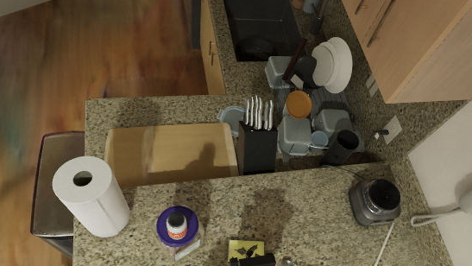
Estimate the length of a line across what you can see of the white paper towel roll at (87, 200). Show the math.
Real span ≈ 15.1 cm
Opposite edges: (73, 214), (114, 177)
Span in pixels = √((114 − 73)² + (214 − 177)²) = 55 px
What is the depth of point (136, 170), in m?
1.26
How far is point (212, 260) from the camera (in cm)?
109.0
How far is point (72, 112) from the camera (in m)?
2.25
